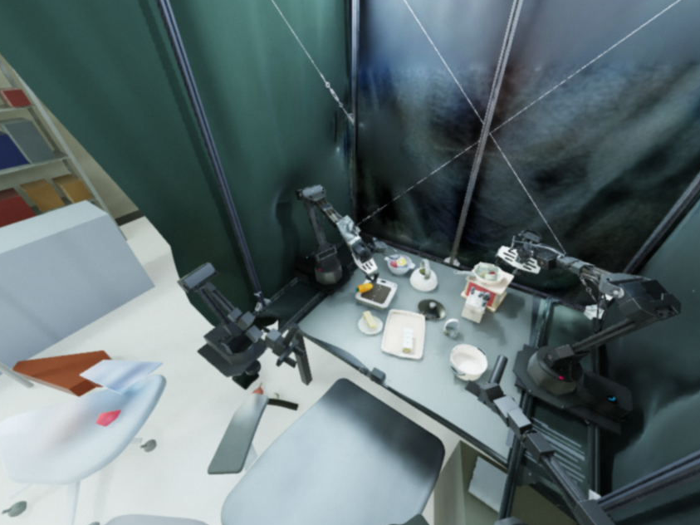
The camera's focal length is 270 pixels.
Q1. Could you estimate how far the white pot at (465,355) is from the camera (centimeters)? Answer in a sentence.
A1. As far as I can tell, the white pot at (465,355) is 100.9 cm from the camera.

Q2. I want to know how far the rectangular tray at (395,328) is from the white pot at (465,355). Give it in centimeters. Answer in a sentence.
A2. Taking depth into account, the rectangular tray at (395,328) and the white pot at (465,355) are 27.1 cm apart.

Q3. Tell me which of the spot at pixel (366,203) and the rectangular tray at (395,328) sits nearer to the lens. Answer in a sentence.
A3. Of the spot at pixel (366,203) and the rectangular tray at (395,328), the one in front from the camera's view is the rectangular tray at (395,328).

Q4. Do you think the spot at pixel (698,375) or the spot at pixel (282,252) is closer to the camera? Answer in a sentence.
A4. Of the spot at pixel (282,252) and the spot at pixel (698,375), the one nearer the lens is the spot at pixel (698,375).

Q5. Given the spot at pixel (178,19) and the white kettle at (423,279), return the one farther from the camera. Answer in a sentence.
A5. Of the spot at pixel (178,19) and the white kettle at (423,279), the one with the larger depth is the white kettle at (423,279).

